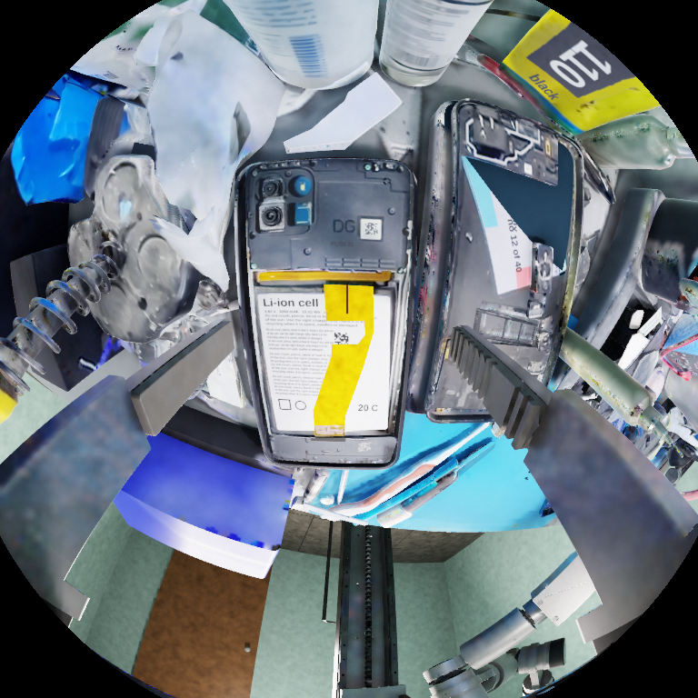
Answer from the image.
Query: Depth reading at the white label slip located at column 334, row 130? Use a full sentence.
Result: Seen from the camera, the white label slip located at column 334, row 130 lies at a depth of 0.093 m.
Query: What is the distance between the camera and the disassembled black phone located at column 492, row 253? Use a full sentence.
Result: The disassembled black phone located at column 492, row 253 appears at a camera distance of 0.109 m.
Query: the point at column 199, row 234 further than 0.1 m from cam
(yes/no)
Result: no
Query: please estimate depth for the crumpled white sheet located at column 190, row 121
Use a full sentence.
Result: The crumpled white sheet located at column 190, row 121 lies at roughly 0.062 m from the camera.
Query: At what distance from the camera does the open black phone located at column 338, row 334 appear? Use a full sentence.
Result: In this image, the depth of the open black phone located at column 338, row 334 is roughly 0.127 m.
Query: I want to know how far the point at column 183, row 455 is from the camera. Use a full sentence.
Result: The point at column 183, row 455 sits 0.150 m from the camera.
